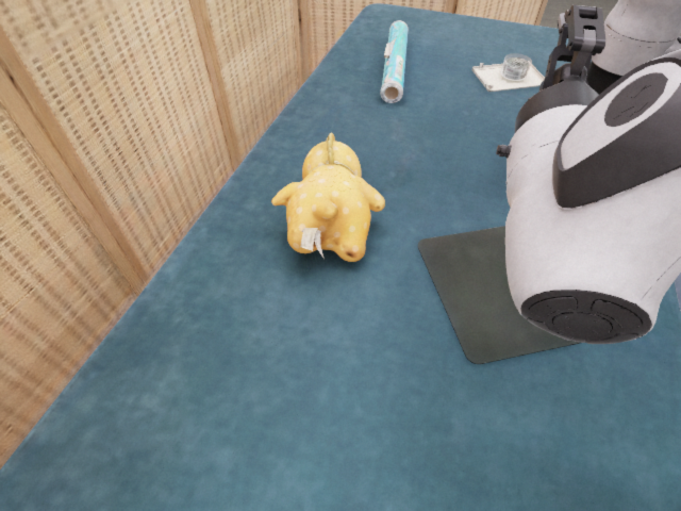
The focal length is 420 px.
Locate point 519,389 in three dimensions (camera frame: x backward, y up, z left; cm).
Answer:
(-50.0, -15.8, -21.2)

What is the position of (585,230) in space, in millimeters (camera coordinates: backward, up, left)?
(-239, 14, -139)

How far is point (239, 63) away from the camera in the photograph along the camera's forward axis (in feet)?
3.867

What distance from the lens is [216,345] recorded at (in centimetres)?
53.3

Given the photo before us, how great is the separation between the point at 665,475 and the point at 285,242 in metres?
0.531

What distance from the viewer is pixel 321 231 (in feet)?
1.871

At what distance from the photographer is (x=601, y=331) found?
10.00 inches

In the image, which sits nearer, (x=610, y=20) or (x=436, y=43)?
(x=610, y=20)

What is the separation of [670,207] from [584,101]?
6.76 inches

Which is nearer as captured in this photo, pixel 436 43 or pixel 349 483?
pixel 349 483

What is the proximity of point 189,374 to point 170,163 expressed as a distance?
0.638m

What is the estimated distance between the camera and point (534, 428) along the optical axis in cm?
47.1

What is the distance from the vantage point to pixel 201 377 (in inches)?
19.96

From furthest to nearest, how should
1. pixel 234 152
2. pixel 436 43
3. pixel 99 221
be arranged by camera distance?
pixel 234 152 → pixel 436 43 → pixel 99 221

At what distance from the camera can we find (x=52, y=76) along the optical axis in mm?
660

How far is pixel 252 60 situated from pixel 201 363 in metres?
1.008

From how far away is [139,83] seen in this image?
0.839m
